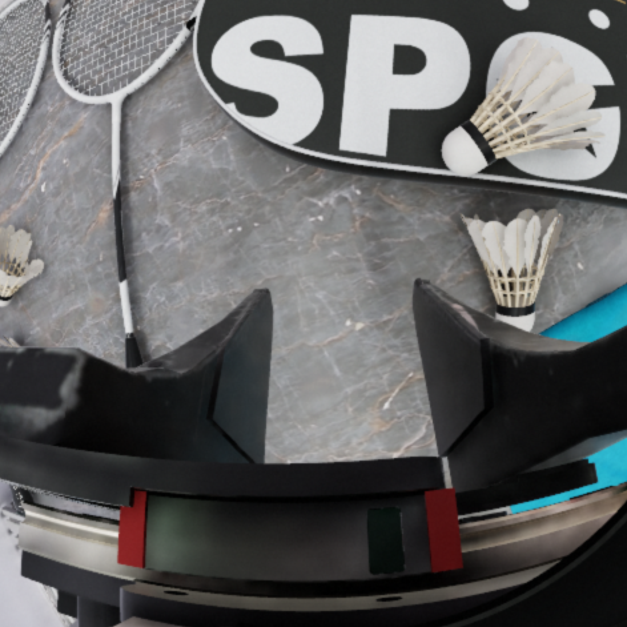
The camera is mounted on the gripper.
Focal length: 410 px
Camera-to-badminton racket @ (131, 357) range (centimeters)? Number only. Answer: 30
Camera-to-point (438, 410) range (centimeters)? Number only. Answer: 13
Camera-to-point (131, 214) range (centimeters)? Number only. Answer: 31
